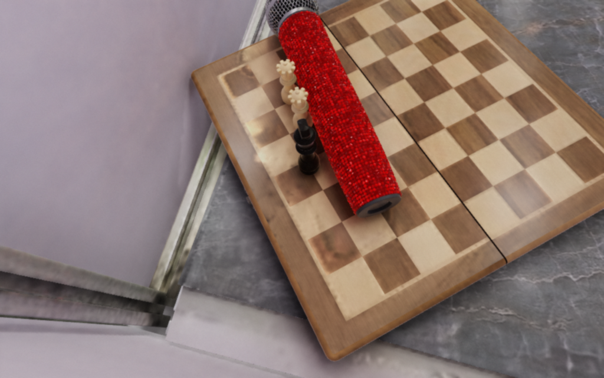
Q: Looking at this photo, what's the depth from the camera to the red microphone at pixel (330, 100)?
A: ~0.271 metres
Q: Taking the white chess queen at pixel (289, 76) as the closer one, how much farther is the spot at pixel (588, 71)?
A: ~0.046 metres
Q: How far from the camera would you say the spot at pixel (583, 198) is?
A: ~0.265 metres
